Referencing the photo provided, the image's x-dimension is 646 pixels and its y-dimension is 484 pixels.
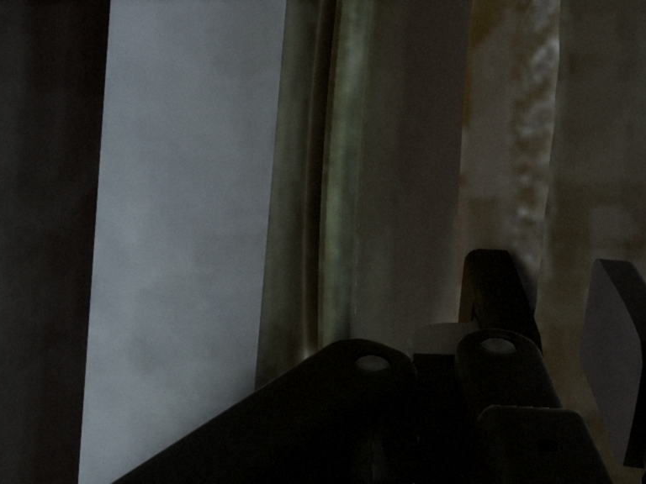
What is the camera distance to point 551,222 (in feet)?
1.372

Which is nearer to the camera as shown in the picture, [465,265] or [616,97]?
[465,265]

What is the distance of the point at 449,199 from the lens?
26.2 centimetres

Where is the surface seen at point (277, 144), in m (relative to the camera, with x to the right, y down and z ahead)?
(-0.007, -0.014, 0.129)

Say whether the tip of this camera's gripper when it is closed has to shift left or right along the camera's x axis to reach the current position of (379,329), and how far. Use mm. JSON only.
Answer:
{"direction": "left", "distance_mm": 29}

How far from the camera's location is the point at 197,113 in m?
0.131

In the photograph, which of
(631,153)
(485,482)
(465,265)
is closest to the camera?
(485,482)

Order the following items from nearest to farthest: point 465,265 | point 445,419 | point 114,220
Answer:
point 445,419 → point 114,220 → point 465,265

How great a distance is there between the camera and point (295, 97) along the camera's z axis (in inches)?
5.22

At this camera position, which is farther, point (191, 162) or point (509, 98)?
point (509, 98)

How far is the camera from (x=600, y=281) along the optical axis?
15.7 centimetres

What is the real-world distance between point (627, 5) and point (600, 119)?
5.4 centimetres

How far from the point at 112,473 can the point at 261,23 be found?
0.239 ft

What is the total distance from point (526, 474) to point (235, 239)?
60 millimetres

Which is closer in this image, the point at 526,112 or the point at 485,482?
the point at 485,482

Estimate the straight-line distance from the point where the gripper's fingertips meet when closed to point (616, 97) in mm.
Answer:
271

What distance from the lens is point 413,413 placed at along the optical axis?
115 millimetres

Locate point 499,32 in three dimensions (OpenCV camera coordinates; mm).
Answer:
(35, -42, 173)

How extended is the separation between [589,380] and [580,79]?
281 millimetres

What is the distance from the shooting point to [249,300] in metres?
0.130

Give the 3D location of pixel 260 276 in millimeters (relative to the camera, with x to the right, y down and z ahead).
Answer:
(-9, 5, 130)

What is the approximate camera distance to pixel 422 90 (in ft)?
0.670

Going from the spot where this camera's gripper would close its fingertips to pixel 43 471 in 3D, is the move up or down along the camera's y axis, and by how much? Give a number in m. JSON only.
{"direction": "down", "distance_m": 0.032}

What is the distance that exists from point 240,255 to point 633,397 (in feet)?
0.206

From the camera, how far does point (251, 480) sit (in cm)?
9.3

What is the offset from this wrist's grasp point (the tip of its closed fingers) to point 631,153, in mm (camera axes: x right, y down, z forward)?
(103, -52, 240)
